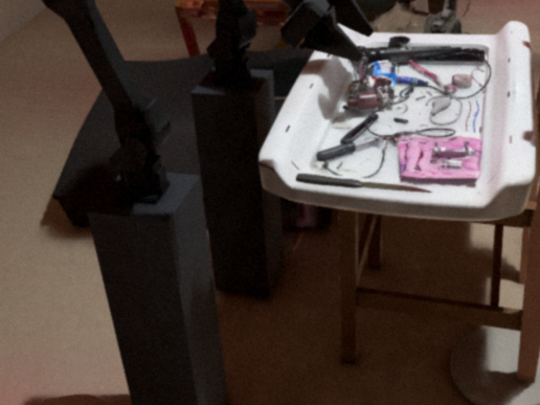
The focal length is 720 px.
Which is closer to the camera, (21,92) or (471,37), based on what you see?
(471,37)

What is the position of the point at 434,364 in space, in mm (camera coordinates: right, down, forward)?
(356, 351, 1554)

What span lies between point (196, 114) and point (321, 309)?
1.827 ft

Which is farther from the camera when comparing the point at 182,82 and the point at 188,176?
the point at 182,82

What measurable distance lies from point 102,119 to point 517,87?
1.319 meters

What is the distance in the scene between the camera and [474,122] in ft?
4.275

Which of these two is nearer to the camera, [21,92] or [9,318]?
[9,318]

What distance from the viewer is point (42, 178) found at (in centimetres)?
229.4

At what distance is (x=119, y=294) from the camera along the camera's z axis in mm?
1215

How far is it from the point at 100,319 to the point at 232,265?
0.352 m

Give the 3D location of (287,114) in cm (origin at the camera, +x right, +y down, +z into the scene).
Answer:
(3.0, -15.2, 124.6)

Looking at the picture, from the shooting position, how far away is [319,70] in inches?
54.49

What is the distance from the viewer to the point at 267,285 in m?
1.731

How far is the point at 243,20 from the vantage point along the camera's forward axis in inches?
56.34

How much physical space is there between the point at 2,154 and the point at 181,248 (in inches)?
59.55

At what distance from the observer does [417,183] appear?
3.659 ft

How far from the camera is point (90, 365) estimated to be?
162.6cm
